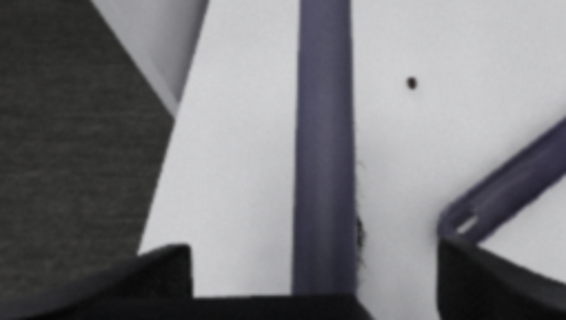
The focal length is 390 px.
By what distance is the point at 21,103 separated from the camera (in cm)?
135.1

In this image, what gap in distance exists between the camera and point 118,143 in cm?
123.5

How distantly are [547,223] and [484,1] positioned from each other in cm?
22.3

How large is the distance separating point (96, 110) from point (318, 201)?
1.288 metres

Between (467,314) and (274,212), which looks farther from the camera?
(274,212)

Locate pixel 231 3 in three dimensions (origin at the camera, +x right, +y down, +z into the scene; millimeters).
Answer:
(-47, -159, 382)

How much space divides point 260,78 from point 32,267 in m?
1.023

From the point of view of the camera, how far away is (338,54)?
182 mm

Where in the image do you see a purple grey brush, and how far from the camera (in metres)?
(327,181), 0.167 metres

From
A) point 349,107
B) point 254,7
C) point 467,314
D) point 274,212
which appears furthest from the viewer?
point 254,7

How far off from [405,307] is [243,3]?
30.7 centimetres

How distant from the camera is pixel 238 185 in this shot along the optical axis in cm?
29.7

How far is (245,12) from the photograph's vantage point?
14.75 inches

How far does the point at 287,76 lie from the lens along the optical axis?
334 mm

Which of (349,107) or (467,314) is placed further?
(349,107)

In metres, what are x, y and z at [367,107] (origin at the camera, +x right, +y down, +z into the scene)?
(0.073, -0.045, 0.310)

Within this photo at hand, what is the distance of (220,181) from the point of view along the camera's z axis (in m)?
0.300

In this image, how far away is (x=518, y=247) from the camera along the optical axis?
0.811ft
